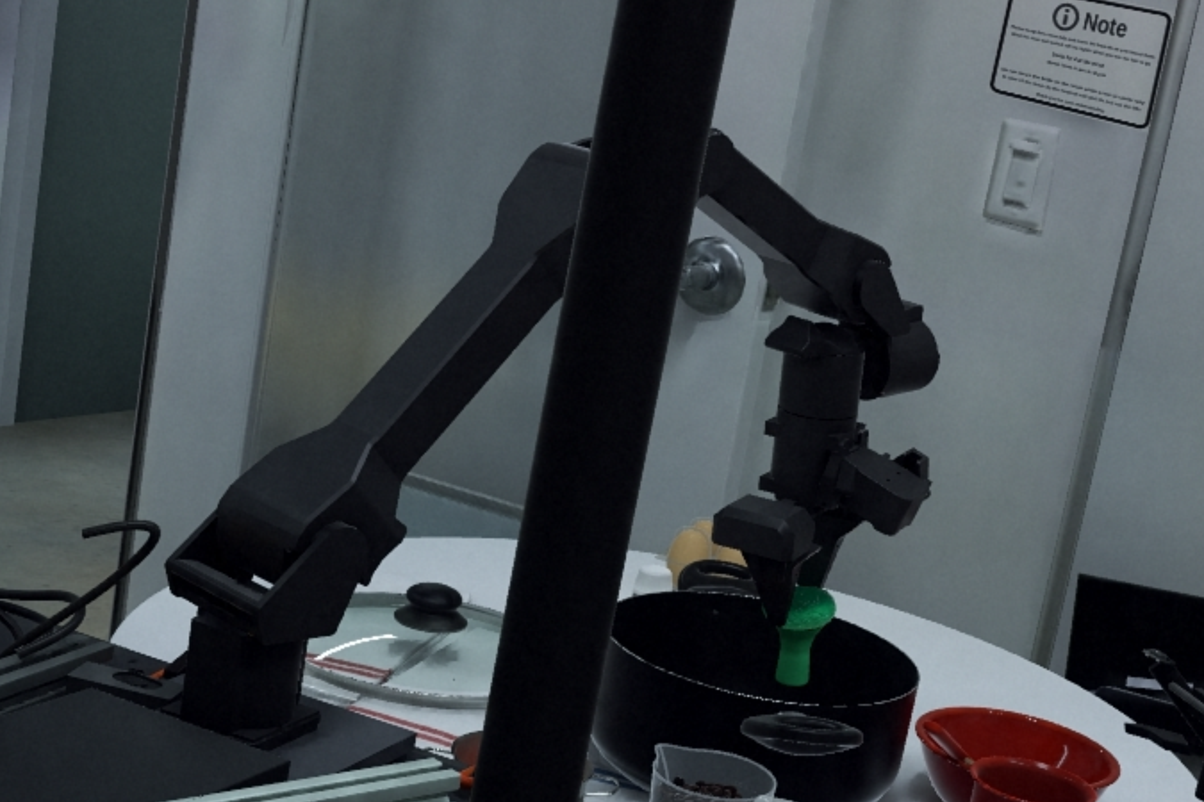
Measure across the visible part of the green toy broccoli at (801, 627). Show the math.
Physical size ≈ 7.7 cm
Opposite edges: (780, 682), (818, 588)
Size in pixels = √((818 − 780)² + (682 − 588)²) = 101 px
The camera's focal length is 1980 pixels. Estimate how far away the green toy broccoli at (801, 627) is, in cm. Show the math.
Depth = focal length × physical size / size in pixels = 1980 × 7.7 / 101 = 151.0 cm
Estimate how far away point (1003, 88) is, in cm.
233.9
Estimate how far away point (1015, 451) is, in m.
2.384
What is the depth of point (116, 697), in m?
1.046
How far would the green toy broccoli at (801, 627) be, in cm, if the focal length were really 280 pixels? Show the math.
Depth = focal length × physical size / size in pixels = 280 × 7.7 / 101 = 21.3 cm
